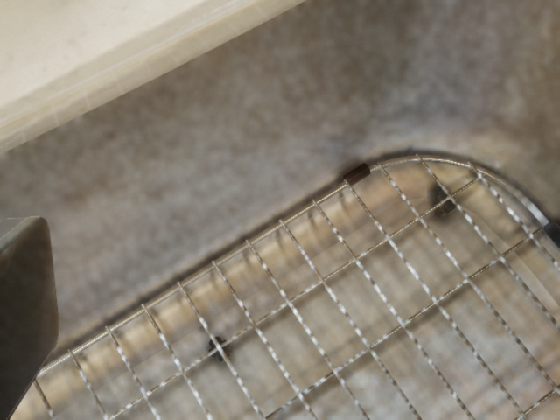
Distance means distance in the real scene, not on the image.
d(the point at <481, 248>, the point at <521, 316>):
2.1 inches.
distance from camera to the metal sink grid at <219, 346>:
16.8 inches.
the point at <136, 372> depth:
18.0 inches.
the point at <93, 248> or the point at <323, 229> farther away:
The point at <323, 229>.
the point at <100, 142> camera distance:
12.4 inches.
